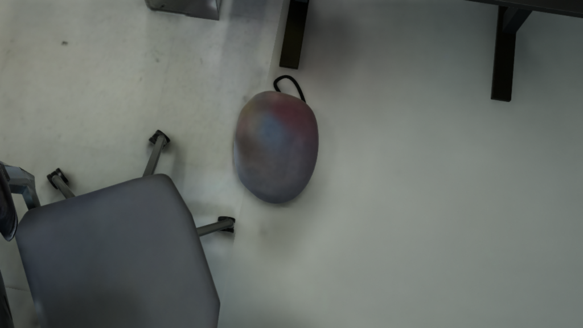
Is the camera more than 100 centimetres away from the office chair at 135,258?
Yep
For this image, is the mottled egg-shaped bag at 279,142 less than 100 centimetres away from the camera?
Nope
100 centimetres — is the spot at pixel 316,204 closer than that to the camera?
Nope
